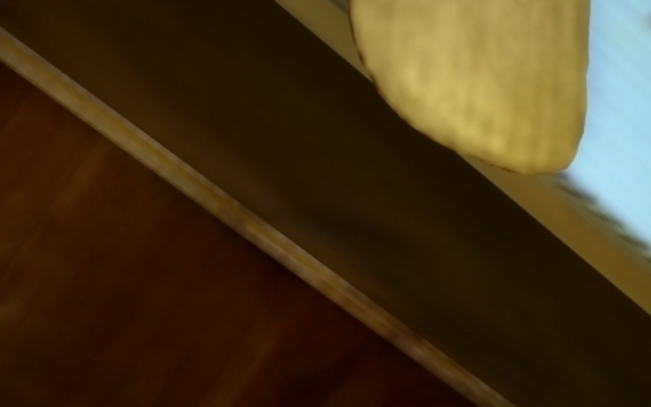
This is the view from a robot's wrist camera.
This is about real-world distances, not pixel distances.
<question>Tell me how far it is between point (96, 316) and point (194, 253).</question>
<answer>0.187 m.</answer>
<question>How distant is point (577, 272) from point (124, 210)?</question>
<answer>0.848 m.</answer>
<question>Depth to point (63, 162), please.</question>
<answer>1.080 m.</answer>
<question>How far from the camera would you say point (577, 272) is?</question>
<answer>0.396 m.</answer>
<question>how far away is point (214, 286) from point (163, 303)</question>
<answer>0.089 m.</answer>
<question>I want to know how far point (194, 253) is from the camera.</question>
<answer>1.155 m.</answer>
